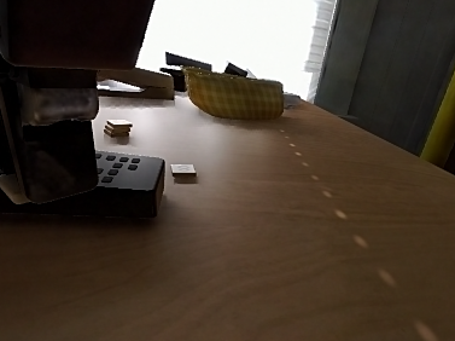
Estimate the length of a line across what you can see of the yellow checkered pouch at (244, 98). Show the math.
True size ≈ 15.8 cm
Endpoints: (187, 89), (283, 105)
Size in the image = sqrt((283 - 187)^2 + (105 - 89)^2) = 97 px
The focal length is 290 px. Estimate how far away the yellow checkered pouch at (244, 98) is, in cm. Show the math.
Depth = focal length * true size / size in the image = 290 * 15.8 / 97 = 47.2 cm
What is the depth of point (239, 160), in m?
0.290
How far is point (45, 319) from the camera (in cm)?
10.7
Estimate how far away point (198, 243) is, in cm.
16.1
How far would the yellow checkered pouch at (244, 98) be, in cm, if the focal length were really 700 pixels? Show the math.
Depth = focal length * true size / size in the image = 700 * 15.8 / 97 = 114.0 cm
